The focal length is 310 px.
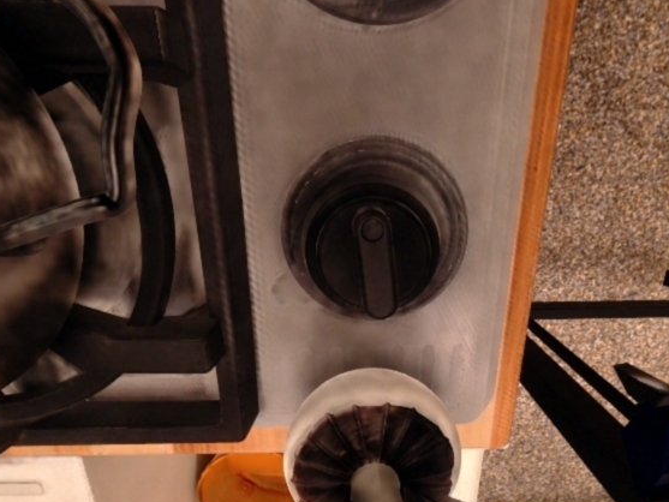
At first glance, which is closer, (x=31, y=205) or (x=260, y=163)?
(x=31, y=205)

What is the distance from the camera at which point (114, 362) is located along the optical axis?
7.5 centimetres

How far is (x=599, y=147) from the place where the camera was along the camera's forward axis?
0.568 meters

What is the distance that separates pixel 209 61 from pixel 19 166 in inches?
1.51

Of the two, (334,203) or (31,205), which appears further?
(334,203)

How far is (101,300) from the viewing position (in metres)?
0.089

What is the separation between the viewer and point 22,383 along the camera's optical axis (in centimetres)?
10.1

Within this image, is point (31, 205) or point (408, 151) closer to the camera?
point (31, 205)

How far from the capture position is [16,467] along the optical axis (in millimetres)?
126

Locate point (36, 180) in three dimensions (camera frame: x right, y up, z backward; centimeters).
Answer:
(-4.6, 1.1, -5.2)

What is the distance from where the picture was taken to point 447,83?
0.238 ft

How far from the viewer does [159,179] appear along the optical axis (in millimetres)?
69

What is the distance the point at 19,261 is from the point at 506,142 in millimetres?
98

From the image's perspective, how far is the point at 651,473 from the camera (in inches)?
6.31

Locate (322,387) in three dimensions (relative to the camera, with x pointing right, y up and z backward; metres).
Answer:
(-0.003, -0.034, -0.079)

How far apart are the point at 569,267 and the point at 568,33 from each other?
0.716 m

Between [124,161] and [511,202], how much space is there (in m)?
0.084
